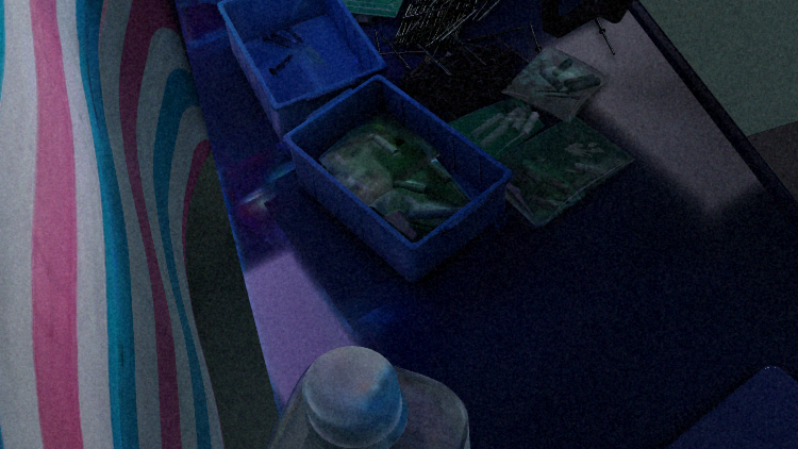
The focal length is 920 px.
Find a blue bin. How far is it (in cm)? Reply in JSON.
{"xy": [483, 186], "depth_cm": 65.6}
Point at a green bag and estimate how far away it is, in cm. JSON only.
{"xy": [553, 87], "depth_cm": 70.8}
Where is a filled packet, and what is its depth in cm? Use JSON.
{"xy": [427, 194], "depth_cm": 64.2}
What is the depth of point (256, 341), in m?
1.487
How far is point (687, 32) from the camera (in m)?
1.821
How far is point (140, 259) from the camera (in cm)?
89.1
